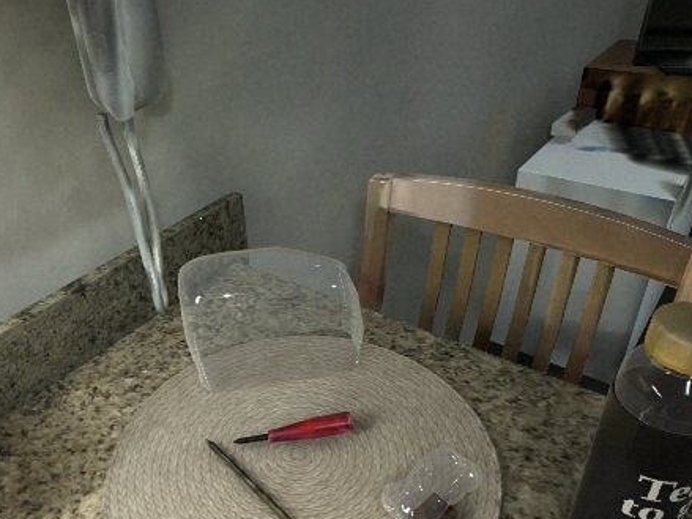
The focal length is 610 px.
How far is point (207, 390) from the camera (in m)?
0.695
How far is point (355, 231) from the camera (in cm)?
123.6
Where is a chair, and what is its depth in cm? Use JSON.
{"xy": [525, 207], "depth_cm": 84.7}
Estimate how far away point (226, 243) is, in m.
0.900
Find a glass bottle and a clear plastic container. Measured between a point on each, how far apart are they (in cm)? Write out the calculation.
Glass bottle: at (659, 467), depth ≈ 41.5 cm
Clear plastic container: at (267, 332), depth ≈ 65.4 cm
Gap in the image plane ≈ 27.7 cm
Depth gap = 65.4 - 41.5 = 23.9 cm
Total distance = √(gap in the image plane² + depth gap²) = √(27.7² + 23.9²) = 36.6 cm
